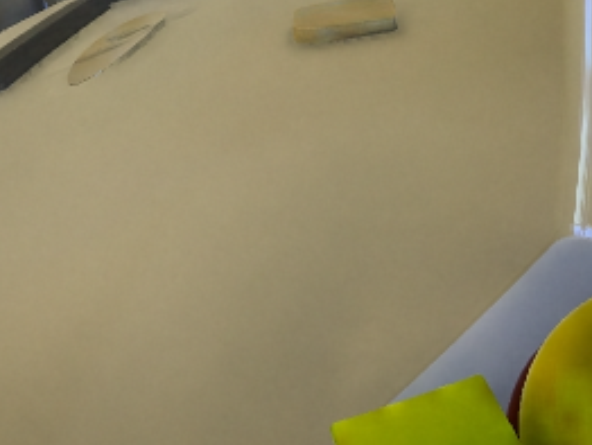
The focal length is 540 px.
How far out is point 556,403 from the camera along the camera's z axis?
0.079 meters

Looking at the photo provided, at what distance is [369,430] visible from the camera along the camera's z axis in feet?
0.266

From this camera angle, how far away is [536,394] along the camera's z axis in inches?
3.35

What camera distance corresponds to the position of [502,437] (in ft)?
0.248

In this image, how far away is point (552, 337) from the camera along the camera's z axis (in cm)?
9.4

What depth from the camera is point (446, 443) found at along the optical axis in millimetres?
77
